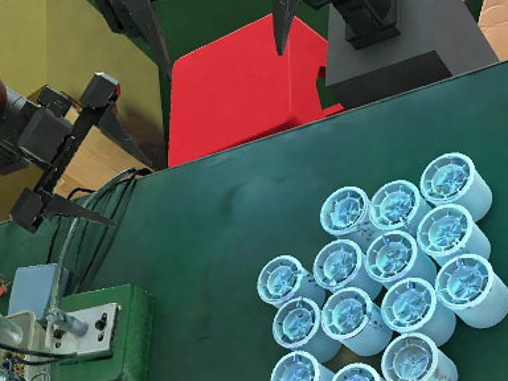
What would a ruler say the light blue cylinder at (467, 273) is, lengthwise? -> close to 7.5 centimetres
Would the light blue cylinder at (467, 273) make it through a 2 centimetres-wide passage? (yes/no) -> No
